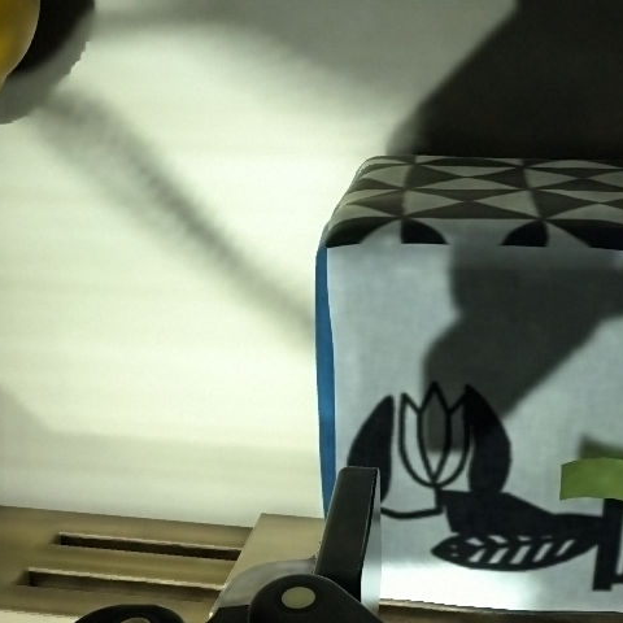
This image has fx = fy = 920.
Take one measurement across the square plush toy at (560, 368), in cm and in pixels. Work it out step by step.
Physical size ≈ 9.7 cm
Opposite edges: (560, 159), (560, 613)
Apparent size = 613 - 159 = 454 px
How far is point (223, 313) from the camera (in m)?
0.258
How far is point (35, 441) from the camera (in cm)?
27.8
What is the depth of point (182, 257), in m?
0.254
